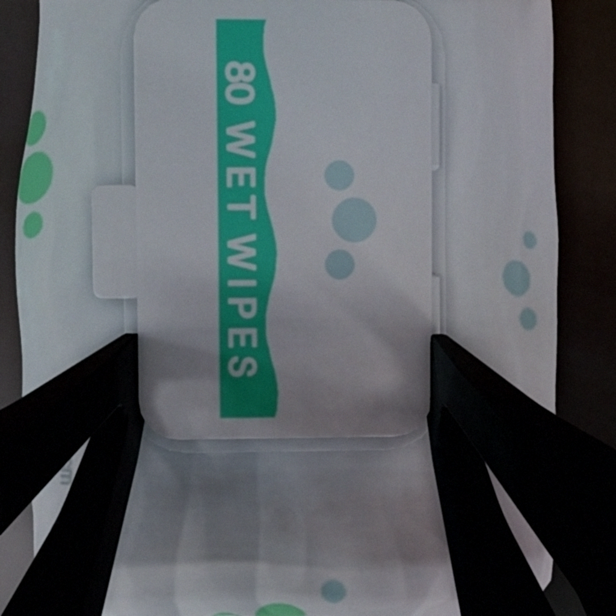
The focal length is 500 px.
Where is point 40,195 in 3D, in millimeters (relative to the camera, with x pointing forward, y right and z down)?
(110, -59, -25)

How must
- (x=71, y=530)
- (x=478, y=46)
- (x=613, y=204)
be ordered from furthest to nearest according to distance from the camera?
(x=613, y=204), (x=478, y=46), (x=71, y=530)

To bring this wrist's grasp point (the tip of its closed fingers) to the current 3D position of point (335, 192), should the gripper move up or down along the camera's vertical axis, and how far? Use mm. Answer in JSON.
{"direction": "up", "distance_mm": 34}

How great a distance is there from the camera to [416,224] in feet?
0.34

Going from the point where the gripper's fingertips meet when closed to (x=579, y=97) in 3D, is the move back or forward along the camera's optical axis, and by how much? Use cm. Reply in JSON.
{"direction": "forward", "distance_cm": 4.5}

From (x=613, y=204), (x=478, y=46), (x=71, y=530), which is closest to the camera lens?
(x=71, y=530)

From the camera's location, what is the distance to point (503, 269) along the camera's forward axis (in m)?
0.11

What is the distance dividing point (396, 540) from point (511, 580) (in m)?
0.03

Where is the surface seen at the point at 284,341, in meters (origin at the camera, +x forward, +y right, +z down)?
(0.102, -0.005, 0.007)

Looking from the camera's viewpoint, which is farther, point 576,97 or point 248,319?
point 576,97

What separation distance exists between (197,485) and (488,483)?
0.06 m

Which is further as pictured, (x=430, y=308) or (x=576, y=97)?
(x=576, y=97)

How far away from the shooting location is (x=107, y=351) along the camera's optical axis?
0.09 metres

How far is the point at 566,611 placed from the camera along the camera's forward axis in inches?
5.52

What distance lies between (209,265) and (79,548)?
2.17 inches

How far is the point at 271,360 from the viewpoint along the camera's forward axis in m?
0.10

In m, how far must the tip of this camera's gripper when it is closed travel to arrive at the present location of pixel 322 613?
0.06

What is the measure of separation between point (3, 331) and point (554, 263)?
0.491 feet

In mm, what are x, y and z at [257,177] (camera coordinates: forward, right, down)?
(101, -10, -26)

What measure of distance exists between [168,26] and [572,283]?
12.6 centimetres

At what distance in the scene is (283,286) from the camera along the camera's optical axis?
10.2 cm

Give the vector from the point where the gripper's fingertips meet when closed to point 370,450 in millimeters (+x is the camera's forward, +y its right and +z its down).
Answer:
(2, 18, 20)

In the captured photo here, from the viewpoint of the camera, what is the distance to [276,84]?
0.10 meters

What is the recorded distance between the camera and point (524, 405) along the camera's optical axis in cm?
7.1

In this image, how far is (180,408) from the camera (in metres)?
0.10

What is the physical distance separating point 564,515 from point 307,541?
0.206 feet

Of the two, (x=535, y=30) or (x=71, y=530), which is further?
(x=535, y=30)
